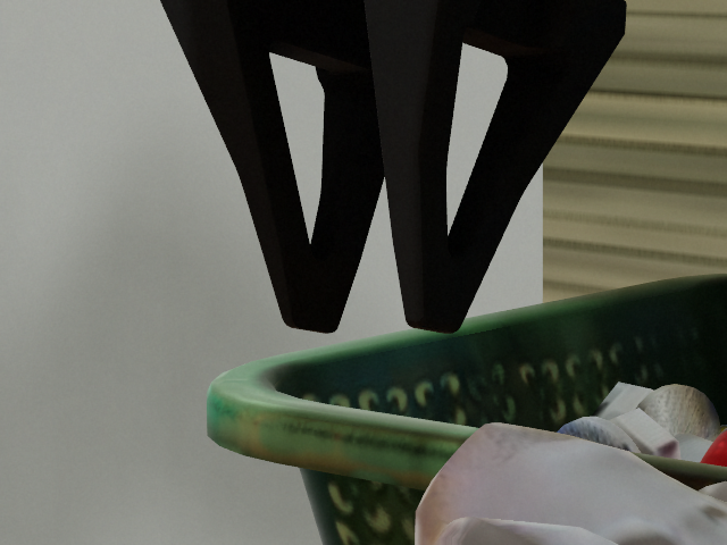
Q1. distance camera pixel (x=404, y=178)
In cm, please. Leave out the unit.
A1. 43.9

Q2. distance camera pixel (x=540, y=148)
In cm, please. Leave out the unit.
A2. 46.3

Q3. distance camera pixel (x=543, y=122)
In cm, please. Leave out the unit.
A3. 46.1

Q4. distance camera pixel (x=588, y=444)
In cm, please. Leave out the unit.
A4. 30.9

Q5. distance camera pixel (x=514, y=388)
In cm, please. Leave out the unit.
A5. 62.4

